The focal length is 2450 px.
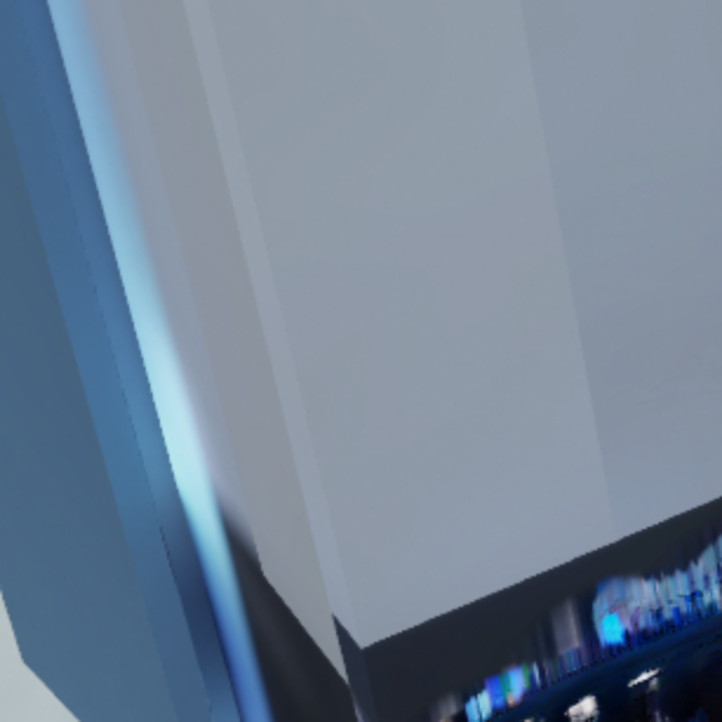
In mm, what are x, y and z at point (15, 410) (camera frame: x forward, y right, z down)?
(2450, -343, 49)

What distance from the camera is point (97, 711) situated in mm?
2655

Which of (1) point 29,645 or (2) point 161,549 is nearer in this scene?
(2) point 161,549

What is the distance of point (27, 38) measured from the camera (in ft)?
6.751

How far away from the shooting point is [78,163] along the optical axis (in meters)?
2.123

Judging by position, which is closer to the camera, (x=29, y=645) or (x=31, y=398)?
(x=31, y=398)

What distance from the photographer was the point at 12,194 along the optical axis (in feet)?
7.078

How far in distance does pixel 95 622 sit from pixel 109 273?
0.481m

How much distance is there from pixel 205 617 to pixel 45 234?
43.4cm

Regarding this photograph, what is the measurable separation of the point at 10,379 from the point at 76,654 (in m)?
0.369

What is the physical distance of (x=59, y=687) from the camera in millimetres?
2767

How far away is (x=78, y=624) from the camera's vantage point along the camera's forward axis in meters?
2.573

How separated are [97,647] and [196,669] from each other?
213mm

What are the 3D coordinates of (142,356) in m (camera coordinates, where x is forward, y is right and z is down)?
(2.221, -0.197, -0.004)

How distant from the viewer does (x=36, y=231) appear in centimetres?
214.1

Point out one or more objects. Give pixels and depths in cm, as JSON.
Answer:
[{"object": "blue fridge door", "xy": [97, 600], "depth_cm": 246.6}]

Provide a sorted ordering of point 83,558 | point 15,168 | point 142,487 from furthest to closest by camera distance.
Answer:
1. point 83,558
2. point 142,487
3. point 15,168

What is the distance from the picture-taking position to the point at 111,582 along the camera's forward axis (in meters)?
2.390
